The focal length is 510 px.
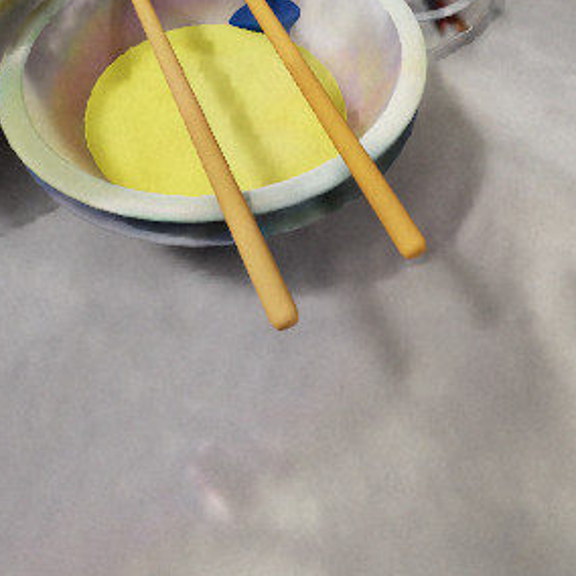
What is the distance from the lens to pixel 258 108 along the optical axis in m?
0.23

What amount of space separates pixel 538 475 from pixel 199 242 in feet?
0.47

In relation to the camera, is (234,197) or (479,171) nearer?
(234,197)

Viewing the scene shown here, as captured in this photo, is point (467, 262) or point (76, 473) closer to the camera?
point (76, 473)

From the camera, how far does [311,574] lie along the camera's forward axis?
177mm

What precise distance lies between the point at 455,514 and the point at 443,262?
9.6 cm

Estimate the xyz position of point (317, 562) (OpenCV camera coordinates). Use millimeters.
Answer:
(10, 85, 178)

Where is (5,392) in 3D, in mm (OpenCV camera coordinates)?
(-107, 37, 204)

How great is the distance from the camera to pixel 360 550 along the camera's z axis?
17.9cm

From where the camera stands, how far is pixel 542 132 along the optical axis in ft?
0.83

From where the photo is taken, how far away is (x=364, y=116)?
21.9cm

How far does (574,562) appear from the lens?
0.18m

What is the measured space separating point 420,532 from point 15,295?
7.15 inches

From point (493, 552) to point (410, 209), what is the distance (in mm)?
134

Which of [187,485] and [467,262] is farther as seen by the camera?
[467,262]

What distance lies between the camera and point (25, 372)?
8.17 inches

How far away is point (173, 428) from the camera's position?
0.20 meters

